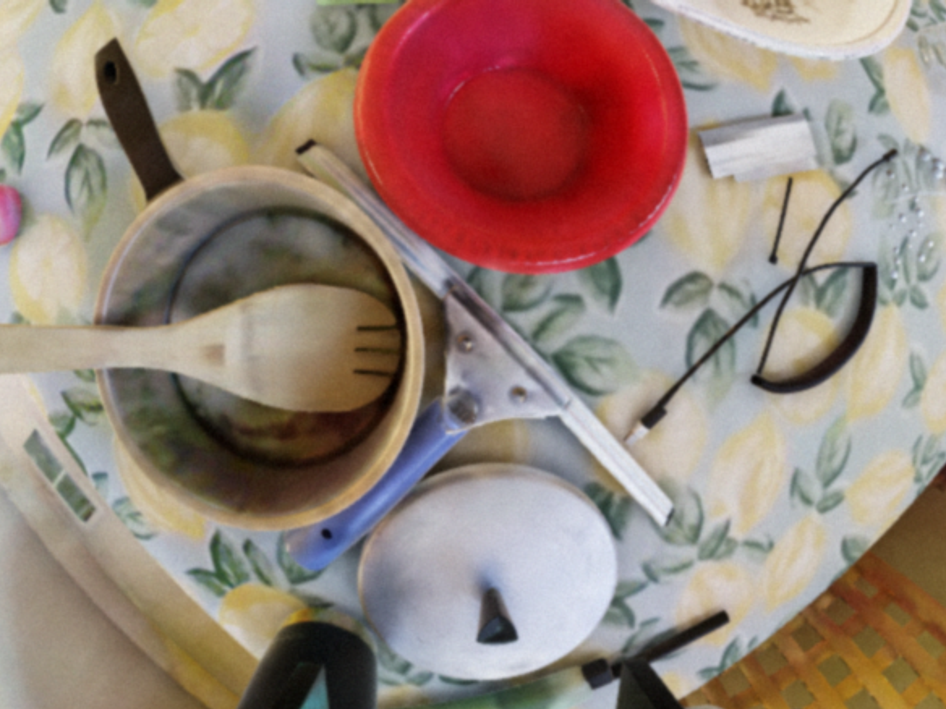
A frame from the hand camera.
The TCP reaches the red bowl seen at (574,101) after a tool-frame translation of 58 mm to the right, 245 mm up and 82 mm forward.
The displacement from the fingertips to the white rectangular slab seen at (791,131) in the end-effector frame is 201 mm to the right, 250 mm up and 80 mm forward.
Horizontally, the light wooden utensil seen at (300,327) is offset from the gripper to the left.
